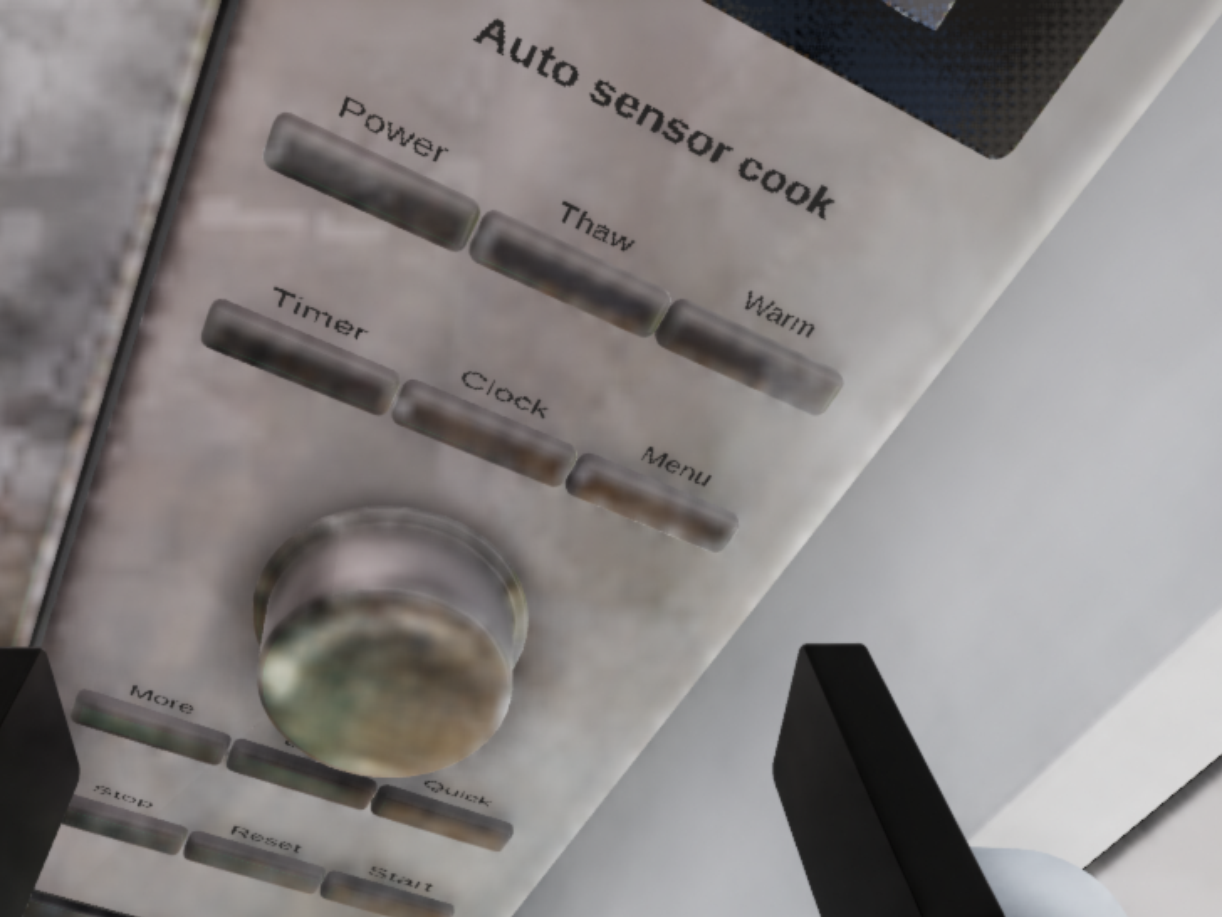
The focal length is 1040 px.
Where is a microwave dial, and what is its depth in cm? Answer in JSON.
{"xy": [425, 635], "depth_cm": 12.0}
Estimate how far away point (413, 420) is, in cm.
11.7
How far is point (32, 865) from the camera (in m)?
0.11
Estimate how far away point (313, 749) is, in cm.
13.0
